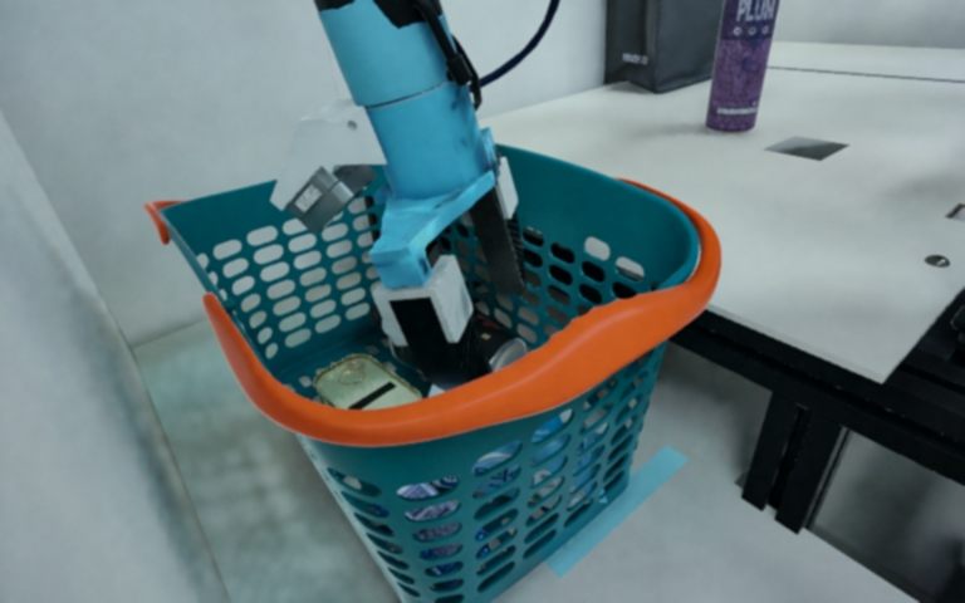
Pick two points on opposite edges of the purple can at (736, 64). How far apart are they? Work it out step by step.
Actual size ~ 5.6 cm
Endpoints: (715, 61), (766, 69)
Apparent size = sqrt((766 - 715)**2 + (69 - 61)**2) = 52 px
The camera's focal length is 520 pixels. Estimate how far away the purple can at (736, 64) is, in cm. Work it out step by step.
Distance from the camera = focal length * actual size / apparent size = 520 * 5.6 / 52 = 56.0 cm
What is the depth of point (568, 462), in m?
0.289
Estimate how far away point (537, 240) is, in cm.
44.7
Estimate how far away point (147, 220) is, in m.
0.557
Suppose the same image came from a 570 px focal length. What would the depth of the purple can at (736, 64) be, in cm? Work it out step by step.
Distance from the camera = focal length * actual size / apparent size = 570 * 5.6 / 52 = 61.4 cm
